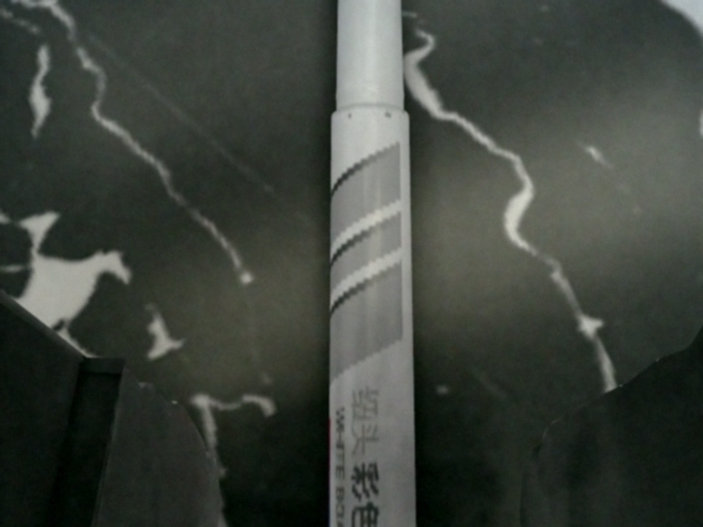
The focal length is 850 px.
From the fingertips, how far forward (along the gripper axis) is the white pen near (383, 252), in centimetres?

About 2 cm along the axis.

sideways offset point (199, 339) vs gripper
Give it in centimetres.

Approximately 2 cm to the left.

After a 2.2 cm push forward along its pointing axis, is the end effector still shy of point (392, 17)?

yes

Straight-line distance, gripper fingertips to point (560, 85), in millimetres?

The gap is 53 mm.

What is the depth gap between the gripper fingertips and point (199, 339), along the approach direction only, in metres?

0.02 m.

